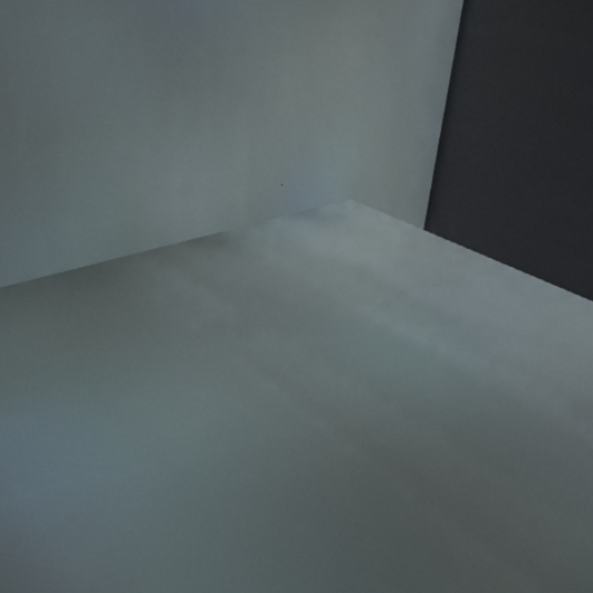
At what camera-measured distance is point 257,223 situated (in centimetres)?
64.7

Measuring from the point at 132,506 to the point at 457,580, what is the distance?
0.159 meters

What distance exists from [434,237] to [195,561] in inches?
17.44

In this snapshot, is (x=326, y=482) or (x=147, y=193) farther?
(x=147, y=193)

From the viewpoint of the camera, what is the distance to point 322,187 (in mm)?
690

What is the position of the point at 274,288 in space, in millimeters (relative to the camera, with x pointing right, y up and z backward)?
(-19, 6, -524)

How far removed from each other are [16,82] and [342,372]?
0.307 m

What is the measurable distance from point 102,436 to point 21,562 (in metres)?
0.087

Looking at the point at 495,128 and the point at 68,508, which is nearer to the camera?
the point at 68,508

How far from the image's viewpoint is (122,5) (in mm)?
474

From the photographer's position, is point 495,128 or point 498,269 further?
point 495,128

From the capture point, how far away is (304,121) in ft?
2.087

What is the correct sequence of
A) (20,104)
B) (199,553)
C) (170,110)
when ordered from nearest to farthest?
1. (199,553)
2. (20,104)
3. (170,110)

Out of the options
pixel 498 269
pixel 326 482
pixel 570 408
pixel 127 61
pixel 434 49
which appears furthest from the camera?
pixel 434 49

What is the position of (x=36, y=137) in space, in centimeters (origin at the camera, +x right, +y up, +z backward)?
(-19.5, 11.9, -47.1)

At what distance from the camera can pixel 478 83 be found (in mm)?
746

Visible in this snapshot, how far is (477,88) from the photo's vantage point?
74.9 centimetres

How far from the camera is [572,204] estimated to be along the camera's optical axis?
69.8 centimetres

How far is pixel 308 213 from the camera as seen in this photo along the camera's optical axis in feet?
2.232

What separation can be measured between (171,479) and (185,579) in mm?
62

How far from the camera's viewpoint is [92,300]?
1.600ft

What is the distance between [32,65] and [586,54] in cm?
52.4

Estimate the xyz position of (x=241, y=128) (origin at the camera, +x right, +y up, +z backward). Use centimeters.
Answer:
(-5.1, 15.6, -59.0)
